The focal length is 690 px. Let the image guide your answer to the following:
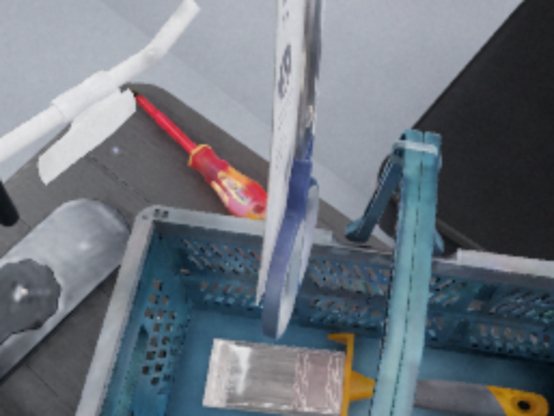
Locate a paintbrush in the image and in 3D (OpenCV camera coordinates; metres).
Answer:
(287, 371), at (0.008, 0.118, 0.486)

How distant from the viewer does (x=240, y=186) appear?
0.55 metres

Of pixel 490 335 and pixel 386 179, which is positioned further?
pixel 490 335

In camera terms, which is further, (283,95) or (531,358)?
(531,358)

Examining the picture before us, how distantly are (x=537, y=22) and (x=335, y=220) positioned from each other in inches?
36.54

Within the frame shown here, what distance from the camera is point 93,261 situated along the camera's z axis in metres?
0.55

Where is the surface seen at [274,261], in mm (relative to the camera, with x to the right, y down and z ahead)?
(-1, 21, 261)

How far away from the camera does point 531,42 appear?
1284mm

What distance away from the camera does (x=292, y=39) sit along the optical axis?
0.21 meters

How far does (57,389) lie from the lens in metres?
0.51

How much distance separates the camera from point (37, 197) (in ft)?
1.92

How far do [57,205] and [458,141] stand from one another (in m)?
0.79

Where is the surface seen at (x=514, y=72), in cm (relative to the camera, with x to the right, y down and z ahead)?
(42.5, -24.0, 125.4)

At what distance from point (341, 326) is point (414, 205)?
10.05 inches

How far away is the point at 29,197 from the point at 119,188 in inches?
3.03

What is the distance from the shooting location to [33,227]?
1.874ft

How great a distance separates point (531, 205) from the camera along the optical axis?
112.6 centimetres

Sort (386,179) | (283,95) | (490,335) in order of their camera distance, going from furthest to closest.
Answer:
(490,335)
(386,179)
(283,95)
